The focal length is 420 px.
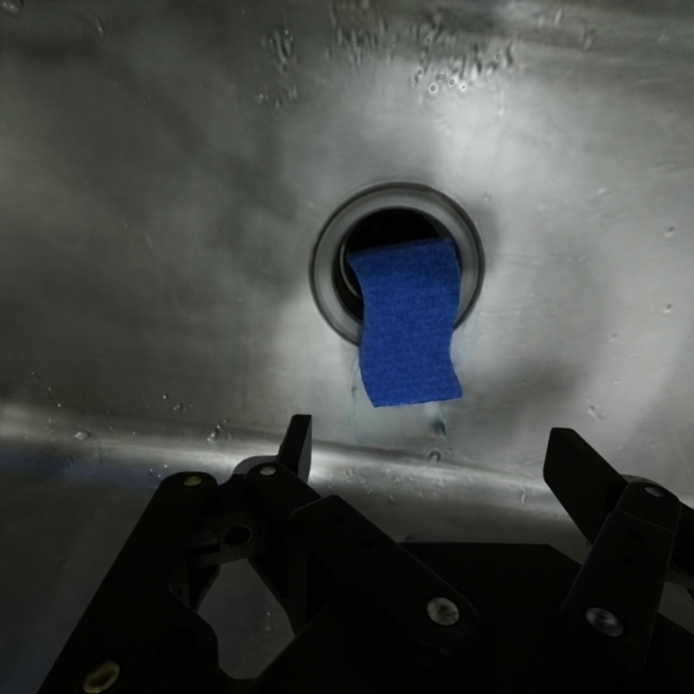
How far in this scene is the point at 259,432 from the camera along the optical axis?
33.9 cm

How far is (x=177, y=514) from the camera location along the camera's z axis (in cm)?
9.2

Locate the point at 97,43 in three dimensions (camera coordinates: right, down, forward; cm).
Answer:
(-14.0, -17.0, 23.4)

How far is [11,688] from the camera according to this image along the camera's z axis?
0.21m

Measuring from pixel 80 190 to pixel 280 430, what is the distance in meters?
0.22

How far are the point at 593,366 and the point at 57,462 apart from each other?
420mm

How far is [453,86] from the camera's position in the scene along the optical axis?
0.23 meters

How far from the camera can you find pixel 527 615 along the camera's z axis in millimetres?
73

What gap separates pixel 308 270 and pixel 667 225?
231 mm

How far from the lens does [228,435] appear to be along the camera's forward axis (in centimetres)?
34.1

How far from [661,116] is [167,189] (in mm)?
296

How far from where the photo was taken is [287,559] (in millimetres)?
110

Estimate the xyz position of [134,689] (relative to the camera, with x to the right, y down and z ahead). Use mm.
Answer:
(-29, 47, 57)

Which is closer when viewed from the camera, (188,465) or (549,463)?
(549,463)

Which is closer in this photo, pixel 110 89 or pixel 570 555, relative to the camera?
pixel 110 89

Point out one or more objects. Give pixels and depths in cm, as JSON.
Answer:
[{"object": "blue sponge", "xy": [390, 286], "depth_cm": 27.7}]

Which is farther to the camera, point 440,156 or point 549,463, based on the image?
point 440,156

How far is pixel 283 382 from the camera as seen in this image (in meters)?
0.32
